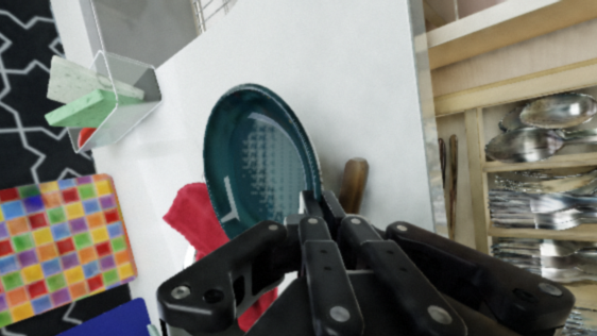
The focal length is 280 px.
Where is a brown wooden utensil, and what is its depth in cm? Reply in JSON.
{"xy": [356, 187], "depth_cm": 20.4}
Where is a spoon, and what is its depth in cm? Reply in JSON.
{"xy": [511, 149], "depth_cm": 27.9}
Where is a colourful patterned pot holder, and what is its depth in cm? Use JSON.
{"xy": [17, 274], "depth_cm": 48.9}
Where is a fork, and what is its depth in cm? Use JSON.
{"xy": [539, 205], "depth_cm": 27.4}
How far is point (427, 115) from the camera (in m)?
0.187
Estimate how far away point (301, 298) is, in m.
0.084
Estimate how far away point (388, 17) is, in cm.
17.7
